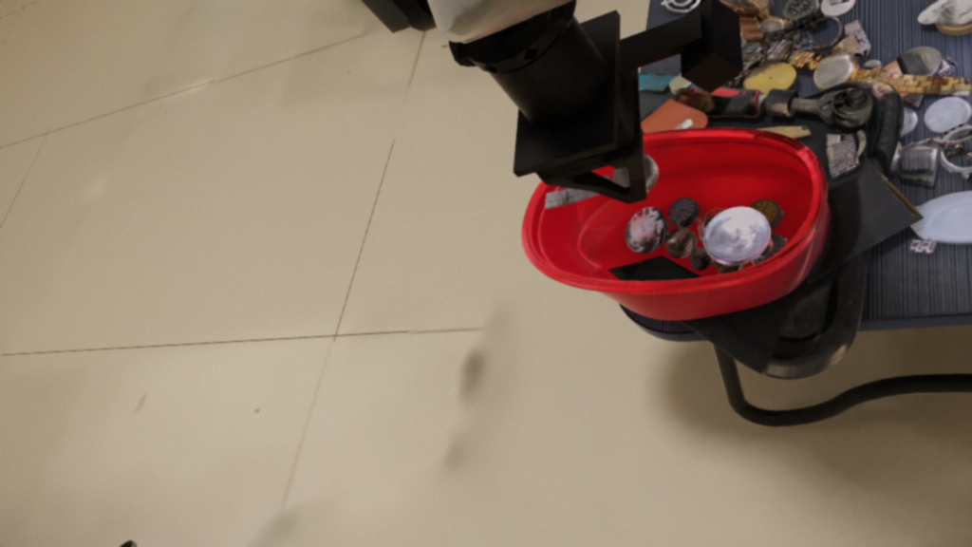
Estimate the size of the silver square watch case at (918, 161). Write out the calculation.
Physical span: about 2.9 cm
Edges: (893, 157), (938, 165)
Span in the image = sqrt((938 - 893)^2 + (165 - 157)^2) = 46 px
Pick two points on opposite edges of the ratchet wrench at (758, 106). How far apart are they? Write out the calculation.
Physical span: about 13.9 cm
Edges: (690, 106), (872, 107)
Span in the image = sqrt((872 - 690)^2 + (107 - 106)^2) = 182 px
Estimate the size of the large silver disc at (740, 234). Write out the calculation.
Physical span: about 4.5 cm
Edges: (704, 247), (769, 225)
Span in the image = sqrt((769 - 704)^2 + (247 - 225)^2) = 69 px
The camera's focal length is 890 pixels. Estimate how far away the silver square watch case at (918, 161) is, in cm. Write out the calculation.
Distance from the camera = focal length * physical span / span in the image = 890 * 2.9 / 46 = 56.1 cm
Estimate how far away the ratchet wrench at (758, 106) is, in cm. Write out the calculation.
Distance from the camera = focal length * physical span / span in the image = 890 * 13.9 / 182 = 68.0 cm
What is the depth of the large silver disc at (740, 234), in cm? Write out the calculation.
Distance from the camera = focal length * physical span / span in the image = 890 * 4.5 / 69 = 58.0 cm
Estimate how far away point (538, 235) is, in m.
0.68
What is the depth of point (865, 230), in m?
0.59
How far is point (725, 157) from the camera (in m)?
0.66
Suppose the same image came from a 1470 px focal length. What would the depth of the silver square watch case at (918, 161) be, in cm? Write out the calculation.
Distance from the camera = focal length * physical span / span in the image = 1470 * 2.9 / 46 = 92.7 cm
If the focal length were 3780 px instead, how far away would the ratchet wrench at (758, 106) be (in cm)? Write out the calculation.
Distance from the camera = focal length * physical span / span in the image = 3780 * 13.9 / 182 = 288.7 cm
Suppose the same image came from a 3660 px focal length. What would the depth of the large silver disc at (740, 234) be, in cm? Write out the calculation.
Distance from the camera = focal length * physical span / span in the image = 3660 * 4.5 / 69 = 238.7 cm
